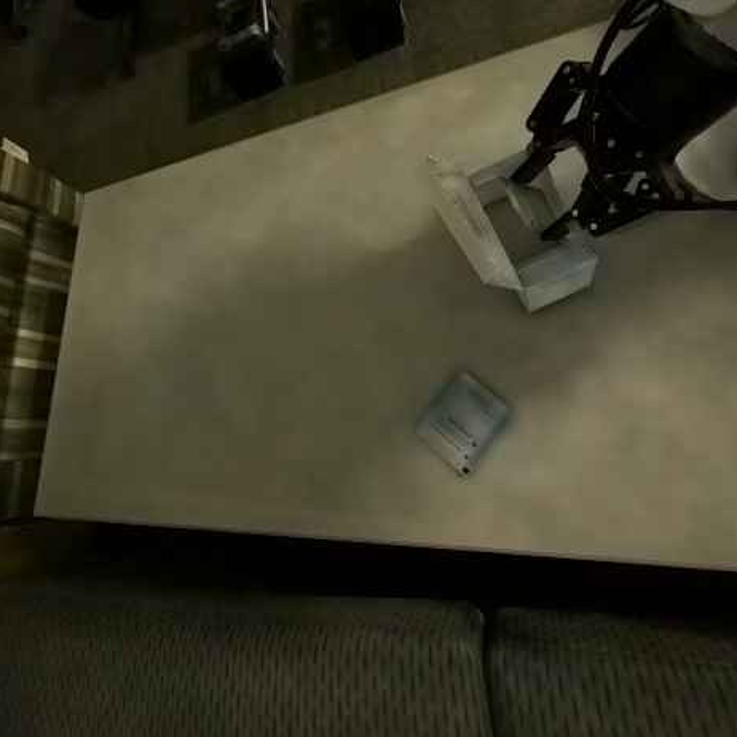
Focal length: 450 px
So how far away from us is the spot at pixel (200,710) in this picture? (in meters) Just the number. 0.556
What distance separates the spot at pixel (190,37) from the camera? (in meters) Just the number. 1.325
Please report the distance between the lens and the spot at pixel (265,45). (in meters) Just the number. 1.054
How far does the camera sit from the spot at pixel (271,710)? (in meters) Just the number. 0.533
